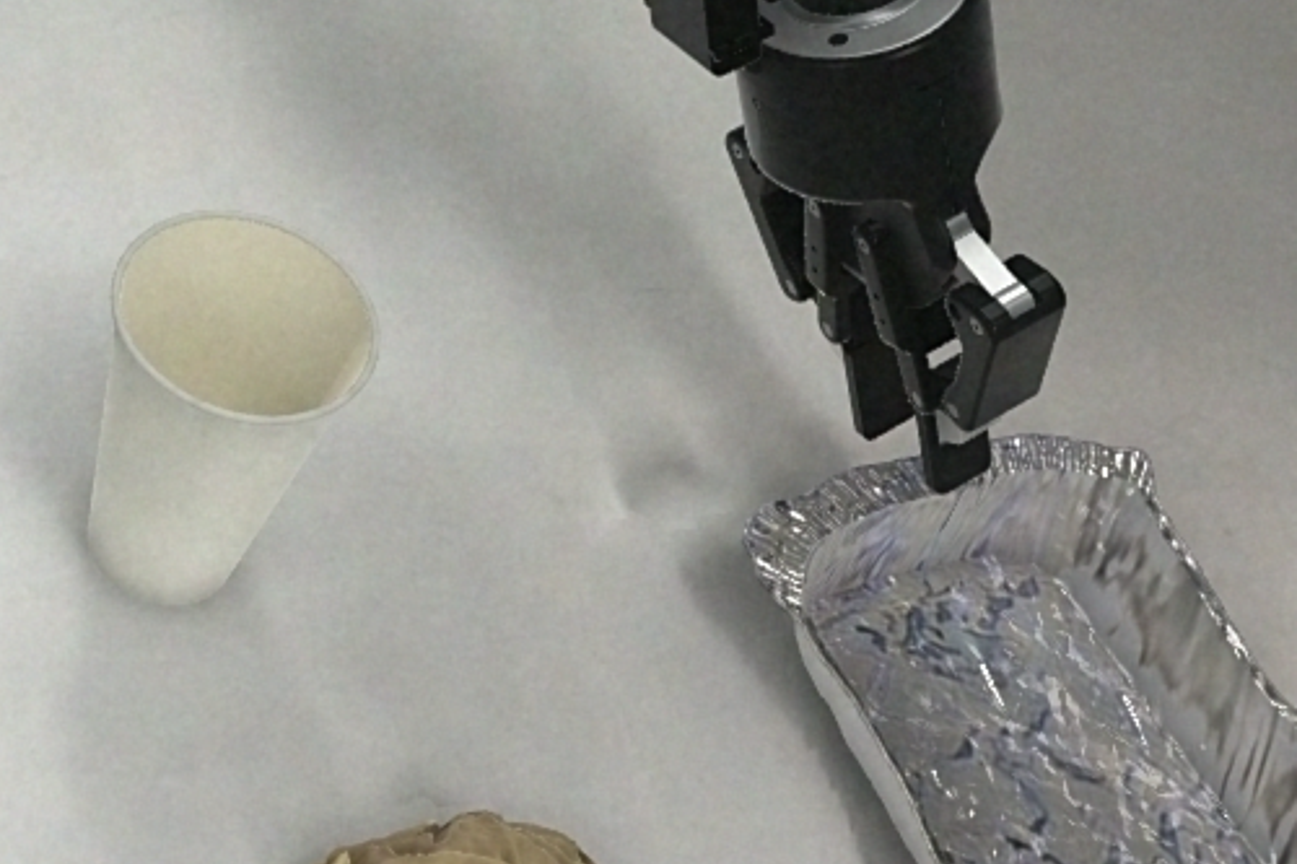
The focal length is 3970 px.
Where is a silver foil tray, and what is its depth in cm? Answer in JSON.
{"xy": [1121, 720], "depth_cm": 126.5}
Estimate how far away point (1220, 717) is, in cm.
125.3
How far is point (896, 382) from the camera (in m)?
1.249
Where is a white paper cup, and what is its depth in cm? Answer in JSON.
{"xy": [188, 406], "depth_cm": 110.9}
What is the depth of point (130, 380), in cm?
112.3
